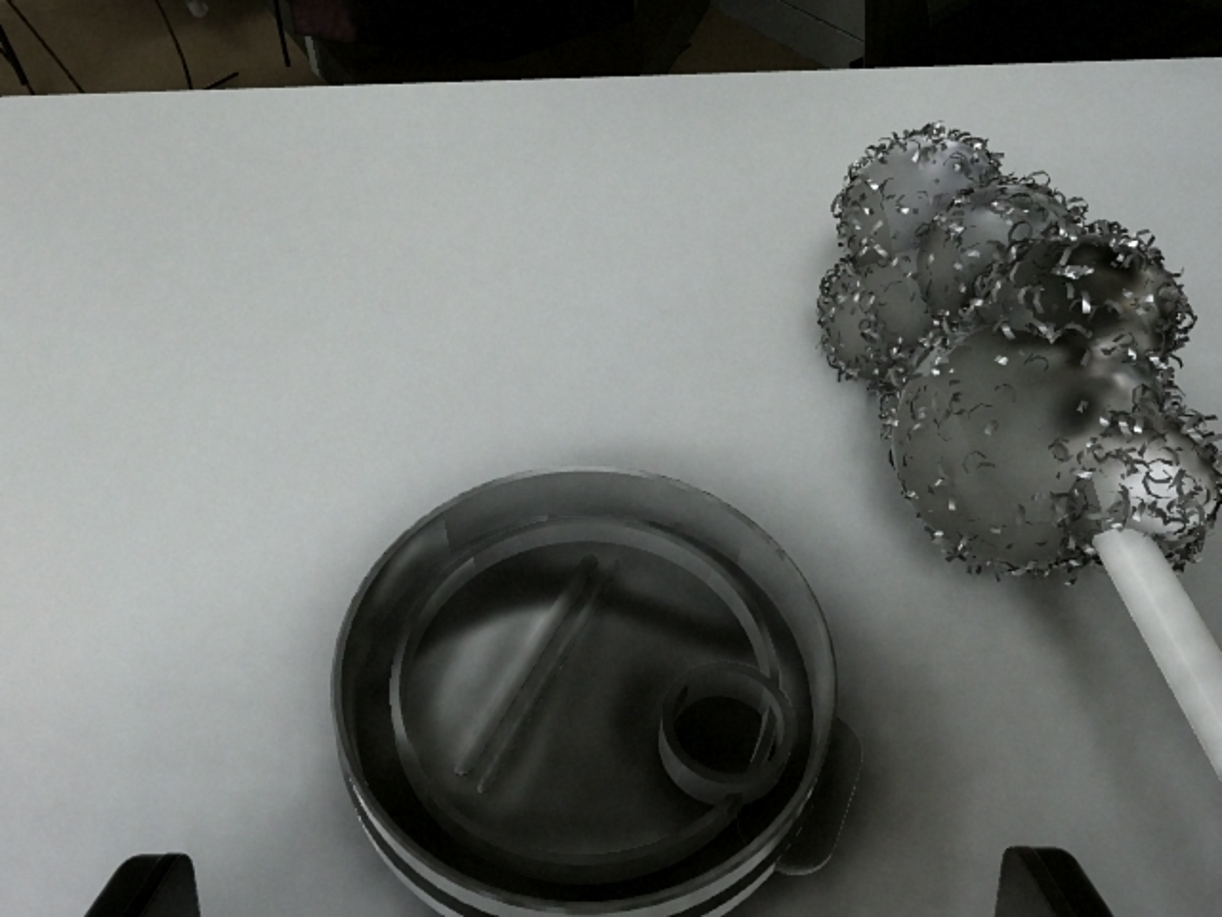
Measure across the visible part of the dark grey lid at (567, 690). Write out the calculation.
True span ≈ 8.2 cm
Edge pixels: (330, 690), (838, 690)
Span in the image = 838 - 330 = 508 px
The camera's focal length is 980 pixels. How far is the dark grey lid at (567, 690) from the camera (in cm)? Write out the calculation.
Distance = focal length * true span / span in the image = 980 * 8.2 / 508 = 15.8 cm
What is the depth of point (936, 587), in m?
0.19
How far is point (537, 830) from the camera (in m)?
0.15
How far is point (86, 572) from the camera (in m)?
0.19
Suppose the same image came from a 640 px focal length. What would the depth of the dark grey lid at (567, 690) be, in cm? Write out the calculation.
Distance = focal length * true span / span in the image = 640 * 8.2 / 508 = 10.3 cm
